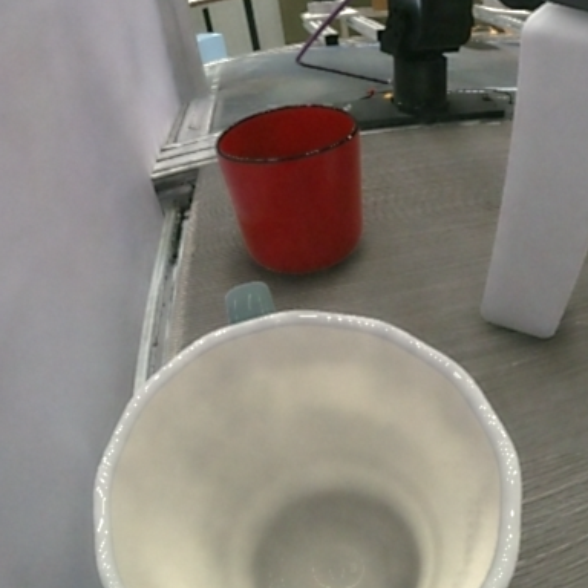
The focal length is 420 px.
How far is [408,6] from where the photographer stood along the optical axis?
33.9 cm

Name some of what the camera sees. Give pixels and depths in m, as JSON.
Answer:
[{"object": "grey blue mug", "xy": [235, 527], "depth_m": 0.132}, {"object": "red mug", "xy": [287, 189], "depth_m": 0.228}, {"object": "white bottle", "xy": [565, 193], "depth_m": 0.152}]

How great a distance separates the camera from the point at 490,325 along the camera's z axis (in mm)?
224

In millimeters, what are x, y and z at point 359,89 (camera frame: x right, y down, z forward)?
(87, -288, 545)

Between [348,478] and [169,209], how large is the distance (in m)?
0.376

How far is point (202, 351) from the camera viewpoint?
0.315 ft

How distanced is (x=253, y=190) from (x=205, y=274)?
0.283ft

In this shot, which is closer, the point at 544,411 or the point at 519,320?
the point at 544,411

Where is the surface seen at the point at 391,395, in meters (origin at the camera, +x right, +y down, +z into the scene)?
(0.025, 0.026, 0.104)

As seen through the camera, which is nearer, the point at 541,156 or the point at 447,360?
the point at 447,360

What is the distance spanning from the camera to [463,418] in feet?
0.259

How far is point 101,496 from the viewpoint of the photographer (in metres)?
0.071

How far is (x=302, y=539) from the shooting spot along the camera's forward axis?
0.153 m

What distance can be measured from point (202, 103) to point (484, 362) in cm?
57.3

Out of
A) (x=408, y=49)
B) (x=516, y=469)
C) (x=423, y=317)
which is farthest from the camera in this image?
(x=408, y=49)

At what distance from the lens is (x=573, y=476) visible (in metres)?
0.152

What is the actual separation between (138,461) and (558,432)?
0.186 m

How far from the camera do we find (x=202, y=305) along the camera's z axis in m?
0.274
